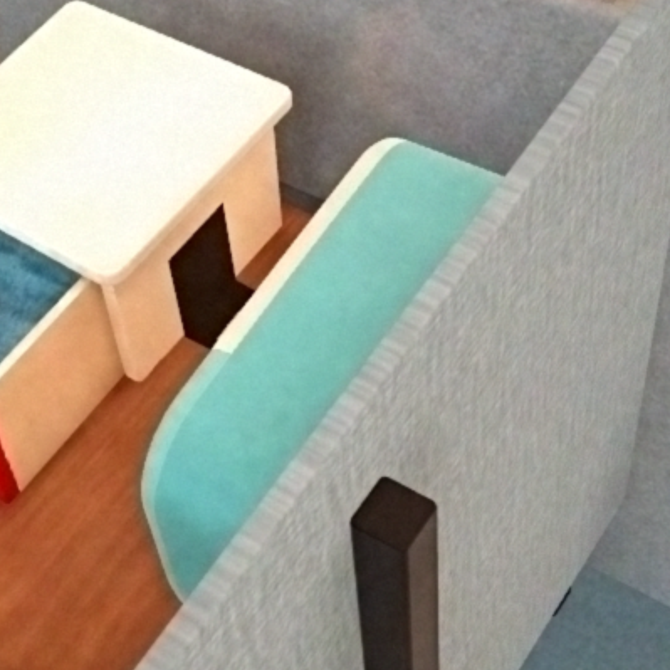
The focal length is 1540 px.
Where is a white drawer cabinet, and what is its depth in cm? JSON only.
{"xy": [193, 146], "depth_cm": 77.3}
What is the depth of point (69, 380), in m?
0.770
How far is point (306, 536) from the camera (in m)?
0.450
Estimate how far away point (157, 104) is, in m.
0.795
